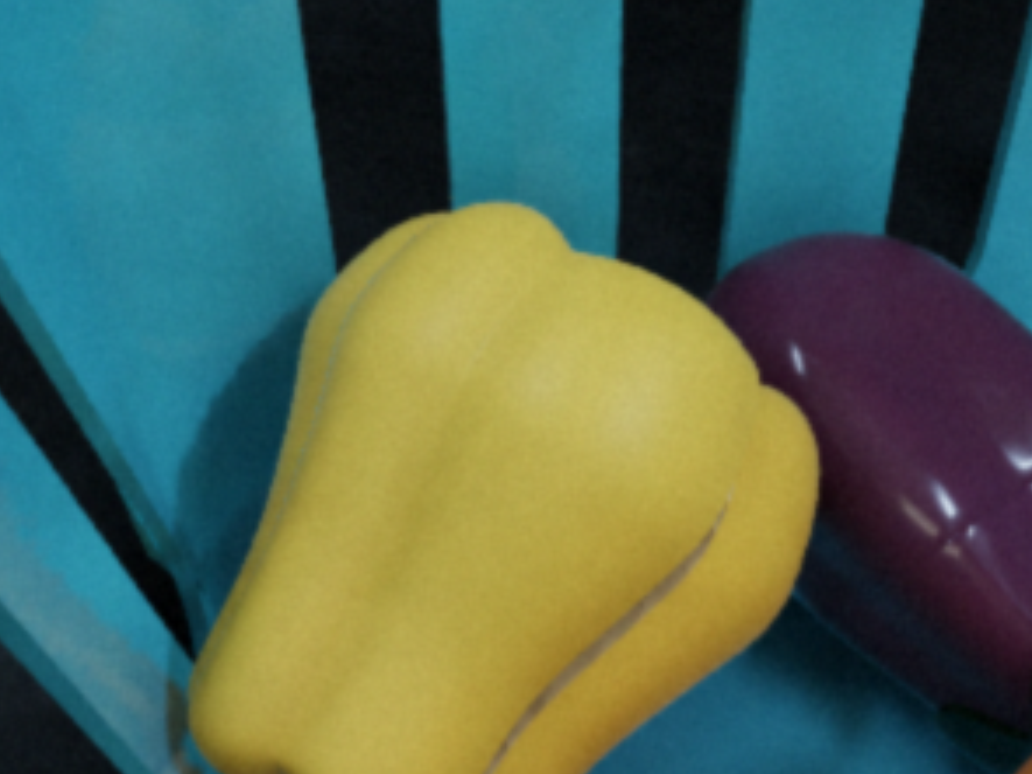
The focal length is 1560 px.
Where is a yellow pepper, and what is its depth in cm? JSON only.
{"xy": [540, 369], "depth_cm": 12.8}
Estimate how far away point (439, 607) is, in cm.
12.9
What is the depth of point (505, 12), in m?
0.151
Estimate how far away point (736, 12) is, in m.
0.236
